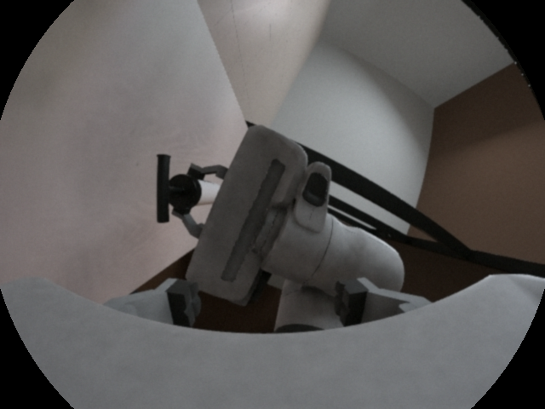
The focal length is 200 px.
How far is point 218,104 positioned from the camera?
350mm

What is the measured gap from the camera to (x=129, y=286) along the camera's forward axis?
277 millimetres

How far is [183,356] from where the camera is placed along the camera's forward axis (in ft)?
0.09

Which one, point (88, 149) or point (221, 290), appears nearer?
point (88, 149)

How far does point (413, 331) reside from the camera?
1.13 inches

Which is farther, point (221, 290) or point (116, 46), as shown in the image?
point (221, 290)

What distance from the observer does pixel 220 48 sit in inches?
49.89

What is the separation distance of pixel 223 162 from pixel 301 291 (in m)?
0.45

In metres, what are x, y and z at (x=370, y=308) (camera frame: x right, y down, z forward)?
(0.041, 0.043, 0.067)

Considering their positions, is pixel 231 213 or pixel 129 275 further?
pixel 129 275

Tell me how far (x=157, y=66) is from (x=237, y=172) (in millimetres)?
157

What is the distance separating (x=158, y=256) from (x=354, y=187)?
39.71 inches

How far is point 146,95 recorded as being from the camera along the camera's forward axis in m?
0.16

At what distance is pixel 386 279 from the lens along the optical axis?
17.9 cm

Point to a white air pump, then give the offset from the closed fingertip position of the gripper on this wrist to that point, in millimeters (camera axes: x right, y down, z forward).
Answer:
(186, 193), offset (-86, -55, 102)

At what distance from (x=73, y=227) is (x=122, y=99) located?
0.14m

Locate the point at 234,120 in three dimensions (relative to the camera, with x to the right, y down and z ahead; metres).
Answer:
(-0.101, -0.224, 0.486)

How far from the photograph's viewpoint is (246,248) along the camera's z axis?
20.3cm
